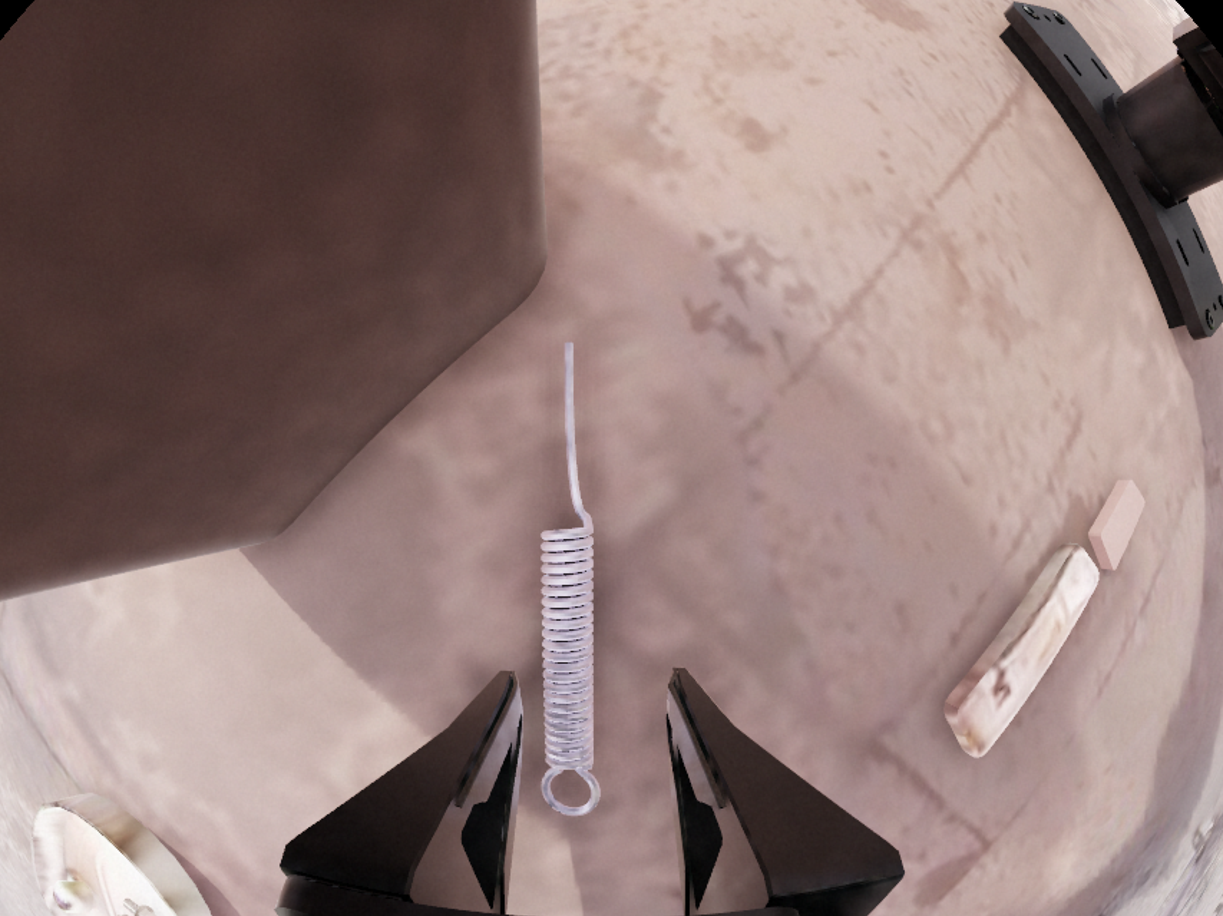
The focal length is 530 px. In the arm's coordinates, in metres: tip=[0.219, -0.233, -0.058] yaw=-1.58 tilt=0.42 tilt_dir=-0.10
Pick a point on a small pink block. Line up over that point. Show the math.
Small pink block: pixel (1126, 508)
Spot straight below the gripper: (595, 683)
Gap right in the image ≈ 0.215 m
Gap up in the image ≈ 0.051 m
Image right, in the arm's axes = (cos(yaw), sin(yaw)) = (cos(-1.58), sin(-1.58)) = (-0.009, -1.000)
Image up, in the arm's axes = (-sin(yaw), cos(yaw)) = (1.000, -0.009)
Move = gap right * image right + gap up * image up = 0.215 * (-0.009, -1.000) + 0.051 * (1.000, -0.009) = (0.049, -0.215) m
New position = tip + move = (0.219, -0.233) + (0.049, -0.215) = (0.268, -0.448) m
Distance to move = sqrt(0.049^2 + (-0.215)^2) = 0.221 m
Lined up already (within 0.02 m)? 0.221 >= 0.02, so no
